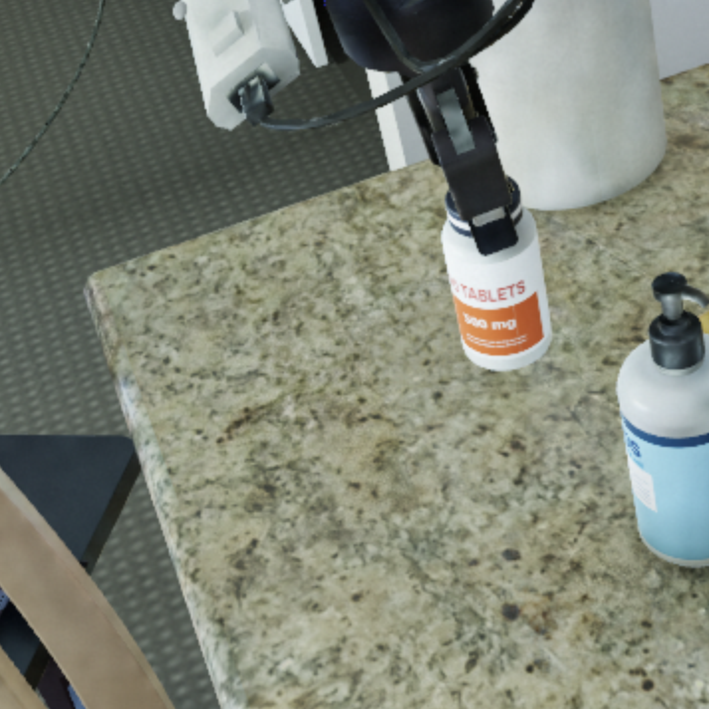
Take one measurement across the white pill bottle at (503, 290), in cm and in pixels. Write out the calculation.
Real size ≈ 4.9 cm
Opposite edges: (453, 298), (543, 284)
Size in the image = sqrt((543 - 453)^2 + (298 - 284)^2) = 91 px
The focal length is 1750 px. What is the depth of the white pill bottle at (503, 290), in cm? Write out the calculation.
Depth = focal length * real size / size in the image = 1750 * 4.9 / 91 = 94.2 cm
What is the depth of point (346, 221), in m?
1.248
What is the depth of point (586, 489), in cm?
101.2
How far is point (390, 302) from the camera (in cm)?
116.9
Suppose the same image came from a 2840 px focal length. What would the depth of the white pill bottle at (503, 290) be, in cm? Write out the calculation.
Depth = focal length * real size / size in the image = 2840 * 4.9 / 91 = 152.9 cm
